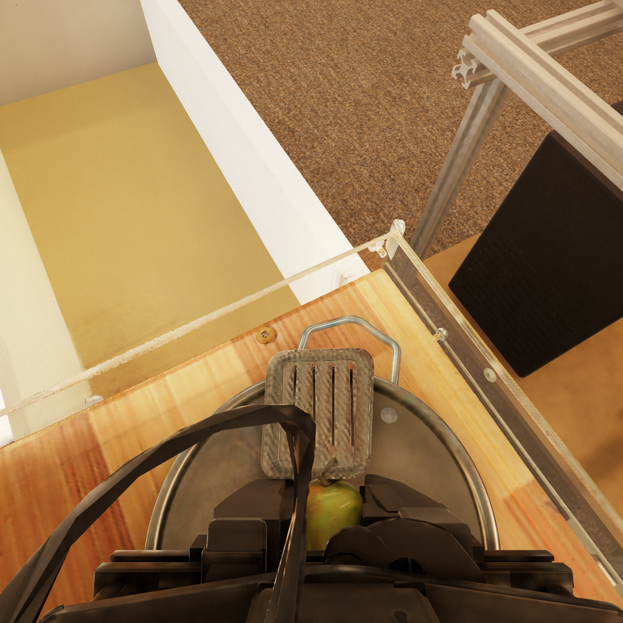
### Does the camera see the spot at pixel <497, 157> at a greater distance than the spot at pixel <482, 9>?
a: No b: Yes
a: No

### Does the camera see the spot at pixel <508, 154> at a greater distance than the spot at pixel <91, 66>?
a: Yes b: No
a: Yes

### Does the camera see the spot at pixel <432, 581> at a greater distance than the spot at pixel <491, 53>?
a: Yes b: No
b: No

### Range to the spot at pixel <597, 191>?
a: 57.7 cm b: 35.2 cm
b: 35.2 cm

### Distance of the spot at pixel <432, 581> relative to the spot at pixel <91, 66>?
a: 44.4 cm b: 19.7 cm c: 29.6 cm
a: 44.4 cm

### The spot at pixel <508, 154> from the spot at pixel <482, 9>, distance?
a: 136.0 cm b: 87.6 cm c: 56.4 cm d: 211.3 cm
c: 56.4 cm

